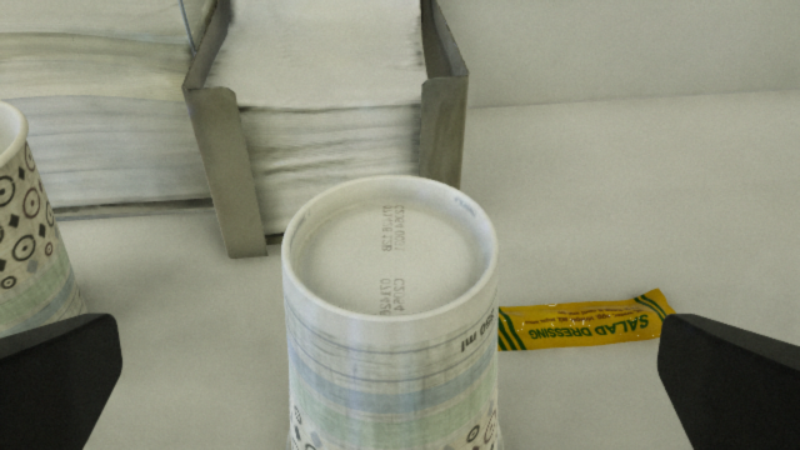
How far does the hand have to reach forward to get level with the surface at (173,314)? Answer in a sentence.
The surface at (173,314) is 19.9 centimetres ahead.
Is the fingertip distance to the yellow packet shorter than 30 centimetres?
Yep
How far is the napkin holder at pixel (235,223) from where the fingertips are? Tell me briefly.
24.7 centimetres, roughly.
fingertips to the surface at (791,286), forward component along the gripper's pointing direction only? Tell me briefly.
21.5 centimetres.
Estimate depth: the surface at (654,286). Answer in a sentence.
That's 31.9 centimetres.
Side offset from my fingertips to the surface at (791,286)? Tell me briefly.
Maybe 22.4 centimetres right.
